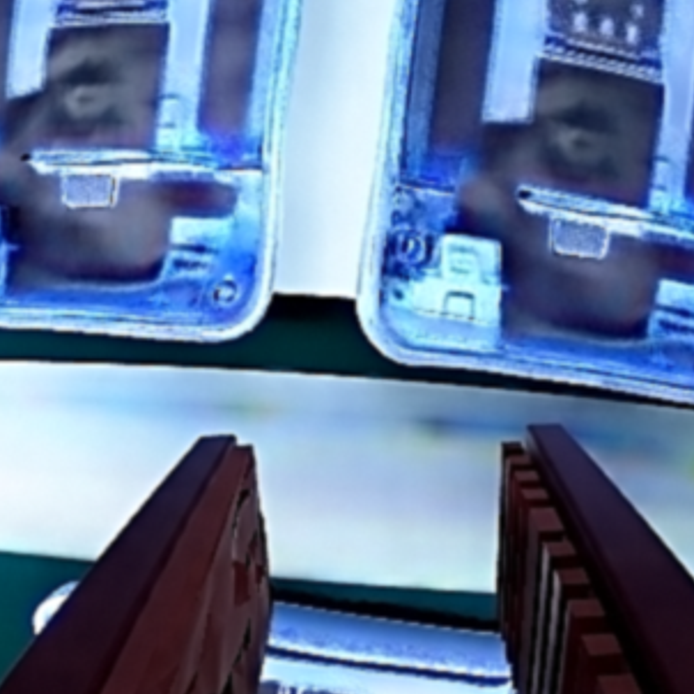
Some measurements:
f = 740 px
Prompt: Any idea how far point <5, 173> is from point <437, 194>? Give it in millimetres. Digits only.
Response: 69

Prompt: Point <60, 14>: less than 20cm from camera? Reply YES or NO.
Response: YES

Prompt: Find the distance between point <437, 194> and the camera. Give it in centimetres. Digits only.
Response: 10.9

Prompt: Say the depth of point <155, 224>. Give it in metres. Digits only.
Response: 0.112

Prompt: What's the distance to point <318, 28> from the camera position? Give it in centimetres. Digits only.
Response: 10.8

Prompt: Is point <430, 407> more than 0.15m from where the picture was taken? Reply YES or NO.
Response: NO

